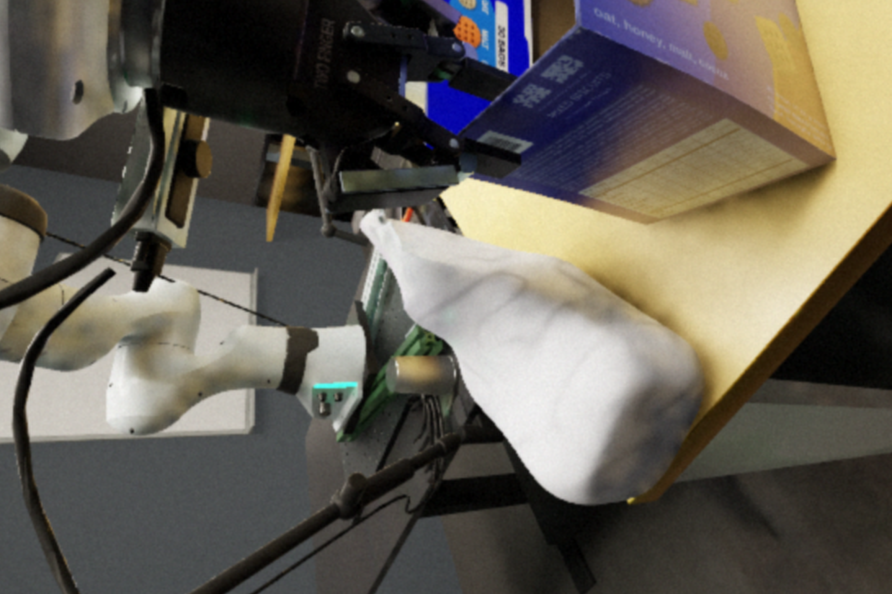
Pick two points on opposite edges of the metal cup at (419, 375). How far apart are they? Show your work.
True size ≈ 10.3 cm
Edges: (385, 375), (455, 375)
Size in pixels = 455 - 385 = 70 px
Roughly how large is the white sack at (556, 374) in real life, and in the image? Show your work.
True size ≈ 27.4 cm
Edges: (384, 259), (676, 455)
Size in pixels = sqrt((676 - 384)^2 + (455 - 259)^2) = 352 px
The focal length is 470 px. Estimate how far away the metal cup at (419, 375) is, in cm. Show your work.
Depth = focal length * true size / size in pixels = 470 * 10.3 / 70 = 69.2 cm
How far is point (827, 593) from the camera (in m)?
0.88
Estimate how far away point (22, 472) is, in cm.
20.7
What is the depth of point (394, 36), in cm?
23.4
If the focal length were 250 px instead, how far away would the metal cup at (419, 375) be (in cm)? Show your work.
Depth = focal length * true size / size in pixels = 250 * 10.3 / 70 = 36.8 cm
